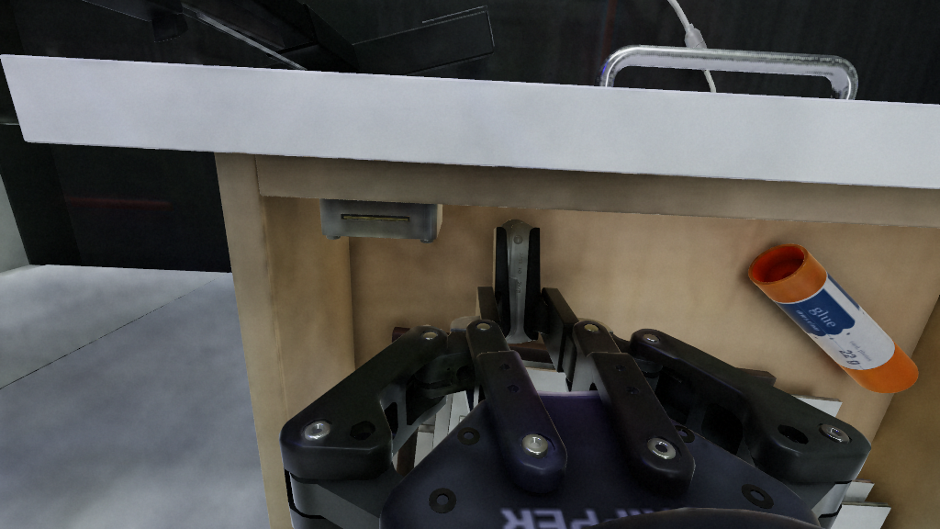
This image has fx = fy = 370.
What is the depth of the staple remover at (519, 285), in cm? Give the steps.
Actual span ≈ 5.6 cm
Opposite edges: (511, 219), (526, 341)
Span in pixels = √((526 − 511)² + (341 − 219)²) = 123 px
Distance from the camera = focal length × actual span ÷ span in pixels = 370 × 5.6 ÷ 123 = 16.8 cm
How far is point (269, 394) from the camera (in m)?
0.132
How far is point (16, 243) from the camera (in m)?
0.807
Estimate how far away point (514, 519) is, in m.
0.065
